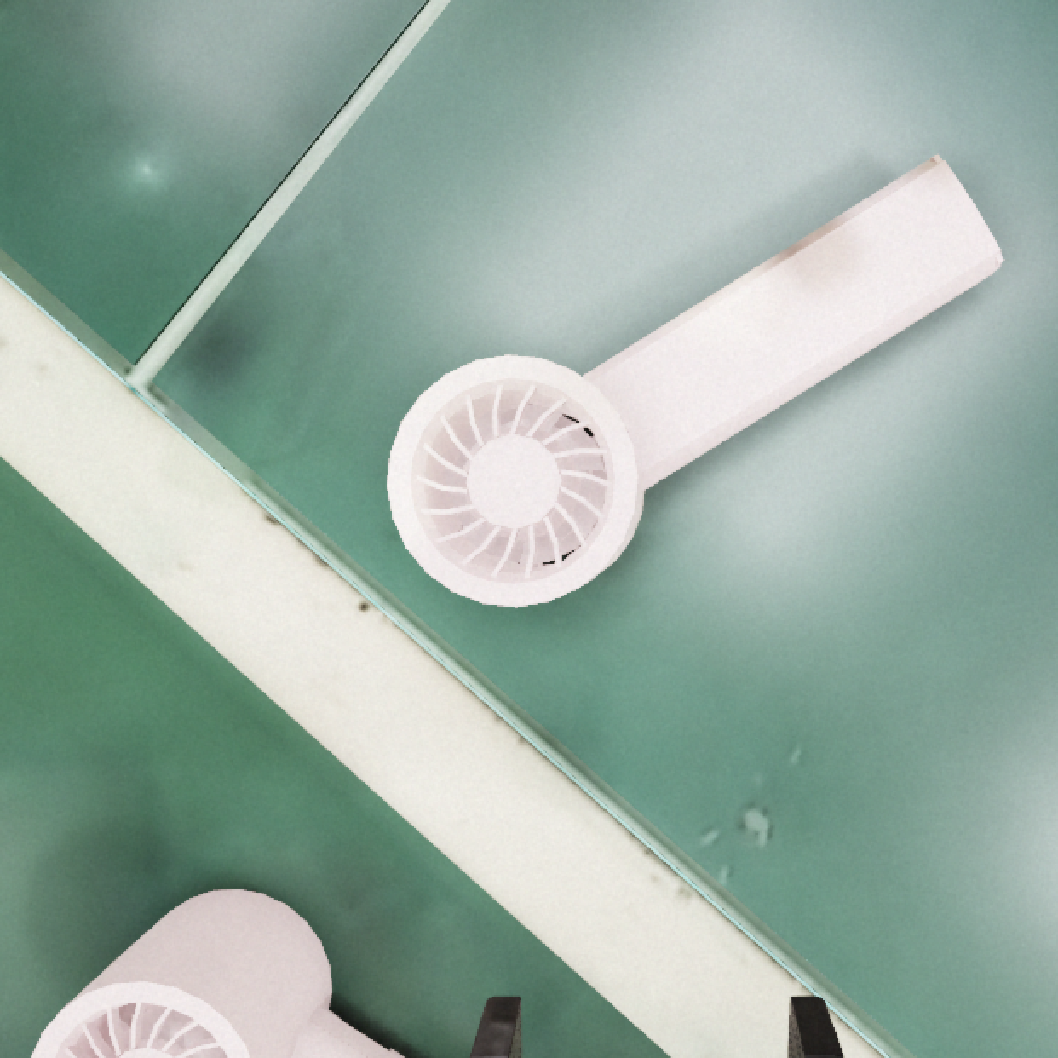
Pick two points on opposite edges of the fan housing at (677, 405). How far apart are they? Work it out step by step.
Actual size ≈ 16.8 cm
Edge pixels: (399, 532), (1003, 258)
Size in the image = sqrt((1003 - 399)^2 + (532 - 258)^2) = 663 px
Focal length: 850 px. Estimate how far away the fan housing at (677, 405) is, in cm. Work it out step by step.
Depth = focal length * actual size / size in the image = 850 * 16.8 / 663 = 21.5 cm
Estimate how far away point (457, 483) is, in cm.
22.2
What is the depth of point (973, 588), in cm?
24.6
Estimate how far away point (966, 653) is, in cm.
24.7
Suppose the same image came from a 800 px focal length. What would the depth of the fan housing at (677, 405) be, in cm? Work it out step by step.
Depth = focal length * actual size / size in the image = 800 * 16.8 / 663 = 20.3 cm
